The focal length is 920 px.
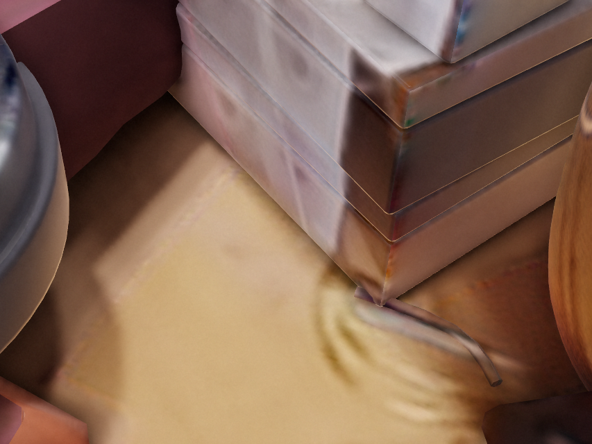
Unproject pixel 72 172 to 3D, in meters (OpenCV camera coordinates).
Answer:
(-0.045, -0.010, 0.184)

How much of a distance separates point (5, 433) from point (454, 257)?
0.300 feet

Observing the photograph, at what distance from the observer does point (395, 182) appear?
0.149m

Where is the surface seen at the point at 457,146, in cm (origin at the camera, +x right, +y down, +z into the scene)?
(2.7, -1.2, 15.3)

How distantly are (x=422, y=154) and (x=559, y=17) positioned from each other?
0.101ft

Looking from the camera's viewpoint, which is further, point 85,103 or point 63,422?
point 85,103

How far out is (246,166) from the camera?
0.198 metres

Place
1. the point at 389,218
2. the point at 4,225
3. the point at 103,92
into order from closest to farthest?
the point at 4,225 → the point at 389,218 → the point at 103,92

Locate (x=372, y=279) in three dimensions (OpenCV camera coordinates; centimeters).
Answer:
(1.4, 1.1, 17.4)

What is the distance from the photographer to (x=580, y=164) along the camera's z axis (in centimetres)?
14.8

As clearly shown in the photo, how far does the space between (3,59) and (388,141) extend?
6.2 cm

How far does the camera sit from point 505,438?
0.505ft

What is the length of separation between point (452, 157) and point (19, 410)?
82mm

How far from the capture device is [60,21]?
166 mm

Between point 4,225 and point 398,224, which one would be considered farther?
point 398,224

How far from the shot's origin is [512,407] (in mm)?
158

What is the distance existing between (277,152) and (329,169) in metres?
0.018

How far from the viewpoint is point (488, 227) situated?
0.185 metres

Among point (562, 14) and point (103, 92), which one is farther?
point (103, 92)

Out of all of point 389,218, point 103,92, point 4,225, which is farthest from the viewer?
point 103,92

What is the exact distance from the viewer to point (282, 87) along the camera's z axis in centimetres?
16.7

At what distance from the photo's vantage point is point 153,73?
19.4 centimetres

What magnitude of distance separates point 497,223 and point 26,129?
9.6 centimetres
